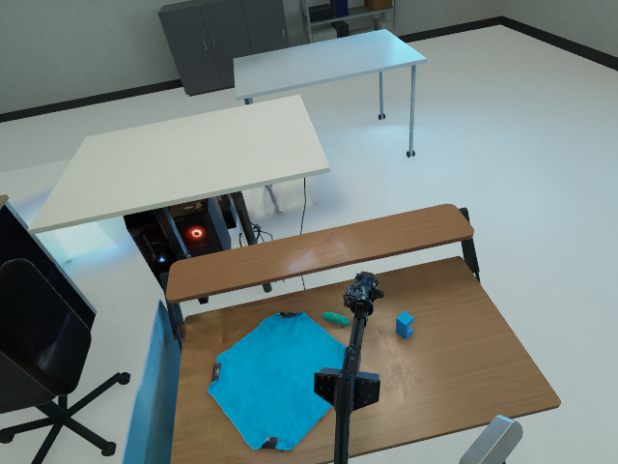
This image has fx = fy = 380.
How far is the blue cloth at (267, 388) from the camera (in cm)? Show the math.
Physical size ~ 30.1 cm
Opposite edges: (234, 425), (322, 328)
Apparent size = sqrt((322 - 234)**2 + (425 - 328)**2) = 131 px
Depth = focal length * physical size / apparent size = 380 * 30.1 / 131 = 87.3 cm
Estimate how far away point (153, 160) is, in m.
1.834
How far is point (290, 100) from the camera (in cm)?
217.4
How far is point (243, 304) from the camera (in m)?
1.086
